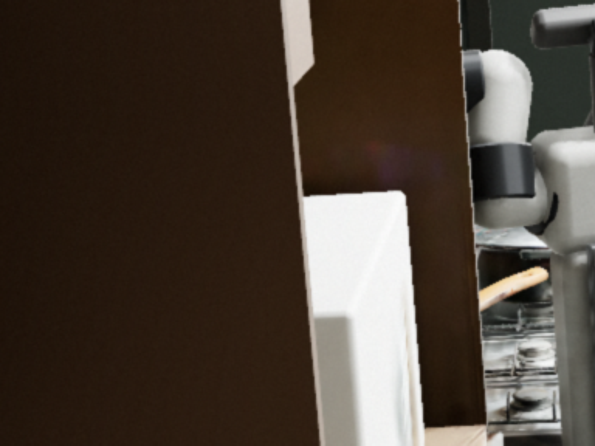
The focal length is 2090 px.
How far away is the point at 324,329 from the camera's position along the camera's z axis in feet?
5.697

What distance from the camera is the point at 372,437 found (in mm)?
1807

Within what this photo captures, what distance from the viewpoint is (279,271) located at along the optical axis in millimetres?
1049

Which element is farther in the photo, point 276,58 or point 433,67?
point 433,67

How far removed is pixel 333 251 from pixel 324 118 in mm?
336

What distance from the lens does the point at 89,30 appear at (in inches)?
40.77

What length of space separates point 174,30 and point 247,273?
5.01 inches

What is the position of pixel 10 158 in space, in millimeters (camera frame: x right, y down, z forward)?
(-145, -32, 1055)

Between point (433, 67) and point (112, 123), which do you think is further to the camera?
point (433, 67)

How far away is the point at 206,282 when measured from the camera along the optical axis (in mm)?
1055

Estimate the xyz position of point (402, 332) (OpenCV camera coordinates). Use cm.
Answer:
(10.5, 11.0, 210.3)

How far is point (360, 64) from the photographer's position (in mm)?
2244

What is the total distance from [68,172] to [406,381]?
1.107 m

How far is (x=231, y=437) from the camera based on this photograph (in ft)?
3.514

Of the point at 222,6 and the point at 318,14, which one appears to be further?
the point at 318,14

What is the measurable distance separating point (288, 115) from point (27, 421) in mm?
214

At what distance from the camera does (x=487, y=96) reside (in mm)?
2307

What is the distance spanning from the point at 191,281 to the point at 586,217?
1314mm

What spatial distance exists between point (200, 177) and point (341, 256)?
897 mm

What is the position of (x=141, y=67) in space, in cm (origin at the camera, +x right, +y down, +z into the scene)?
(-7.7, -7.7, 103.6)

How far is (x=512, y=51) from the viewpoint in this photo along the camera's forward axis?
4.715m
